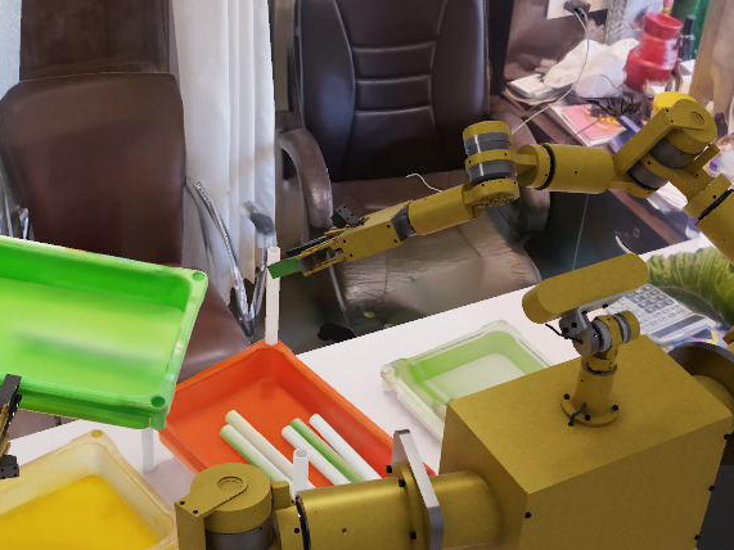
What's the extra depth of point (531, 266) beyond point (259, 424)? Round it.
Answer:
1.0 meters
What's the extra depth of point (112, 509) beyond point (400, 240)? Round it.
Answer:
0.4 meters
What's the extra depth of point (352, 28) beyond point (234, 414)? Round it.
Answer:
1.0 meters
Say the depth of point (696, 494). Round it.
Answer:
1.8 meters
